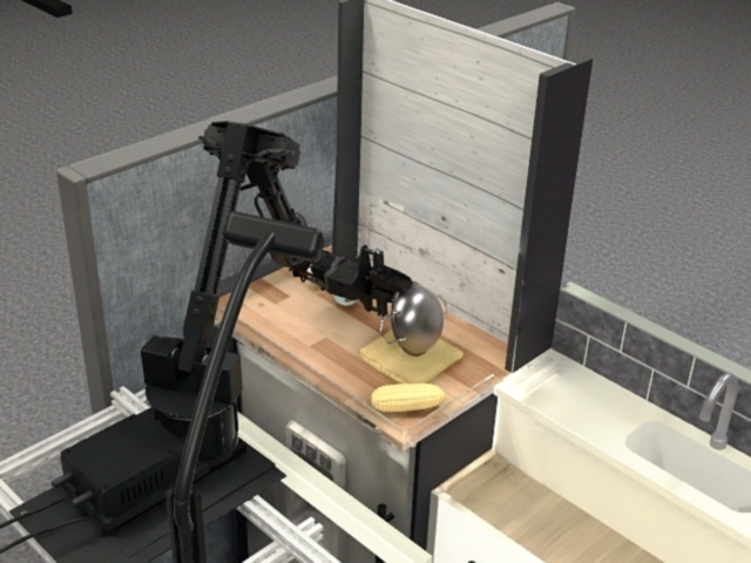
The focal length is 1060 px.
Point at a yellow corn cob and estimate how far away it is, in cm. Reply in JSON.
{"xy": [418, 401], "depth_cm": 129.8}
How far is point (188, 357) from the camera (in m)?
1.153
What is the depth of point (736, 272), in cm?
276.3
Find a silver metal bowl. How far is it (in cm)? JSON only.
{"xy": [412, 334], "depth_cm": 134.4}
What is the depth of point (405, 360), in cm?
139.2
